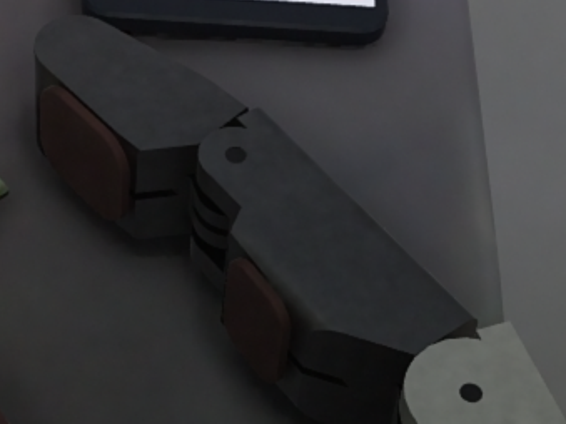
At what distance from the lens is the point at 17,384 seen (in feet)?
1.423

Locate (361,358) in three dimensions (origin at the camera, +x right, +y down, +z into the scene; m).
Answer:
(0.017, 0.032, 0.399)

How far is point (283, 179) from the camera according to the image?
420mm

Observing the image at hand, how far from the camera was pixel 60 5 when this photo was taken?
504 millimetres

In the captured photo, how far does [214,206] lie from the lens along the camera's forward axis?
0.429m

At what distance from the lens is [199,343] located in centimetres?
44.7

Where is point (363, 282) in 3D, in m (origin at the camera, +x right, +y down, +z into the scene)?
(0.017, 0.016, 0.404)

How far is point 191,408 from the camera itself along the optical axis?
0.436 meters

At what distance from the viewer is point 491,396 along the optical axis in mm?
388

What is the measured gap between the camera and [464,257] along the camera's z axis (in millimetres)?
471

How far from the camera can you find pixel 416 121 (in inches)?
19.52
